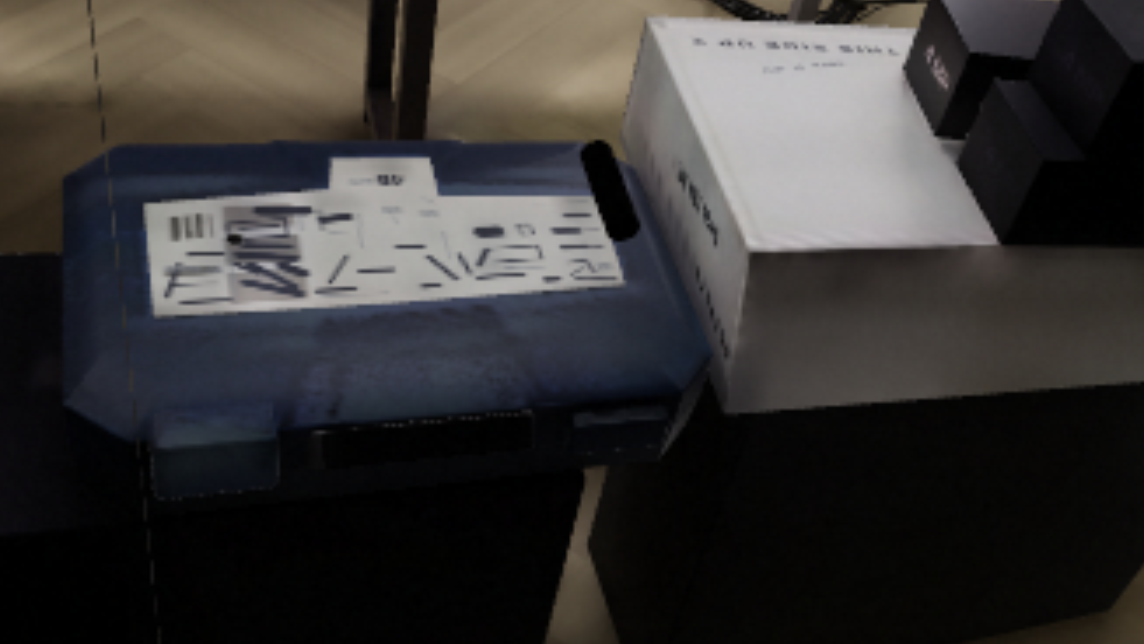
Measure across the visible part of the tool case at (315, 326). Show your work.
Actual size ≈ 37.5 cm
Edges: (63, 332), (695, 317)
Size in the image = √((695 - 63)² + (332 - 317)²) = 632 px
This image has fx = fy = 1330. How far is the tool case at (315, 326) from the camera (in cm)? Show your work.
Depth = focal length · actual size / size in the image = 1330 · 37.5 / 632 = 78.9 cm
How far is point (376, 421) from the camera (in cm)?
77.1
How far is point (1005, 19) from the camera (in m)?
0.97
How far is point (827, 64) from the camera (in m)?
1.01
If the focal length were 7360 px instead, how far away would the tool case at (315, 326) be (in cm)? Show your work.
Depth = focal length · actual size / size in the image = 7360 · 37.5 / 632 = 436.7 cm
